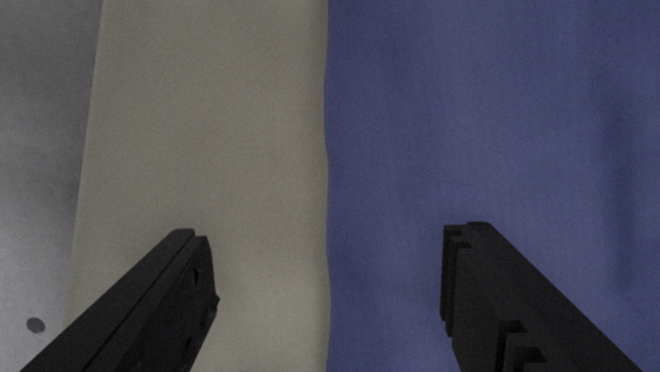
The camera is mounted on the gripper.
- the surface at x=369, y=9 z-depth: 2 in.
- distance from camera to the surface at x=579, y=267: 3 in.
- the surface at x=180, y=340 depth value: 2 in.
- Euclidean distance the surface at x=369, y=9 to the surface at x=579, y=267: 2 in.
- dist the surface at x=646, y=125 to the surface at x=180, y=340: 3 in.
- real distance the surface at x=335, y=27 to the surface at x=424, y=167: 1 in.
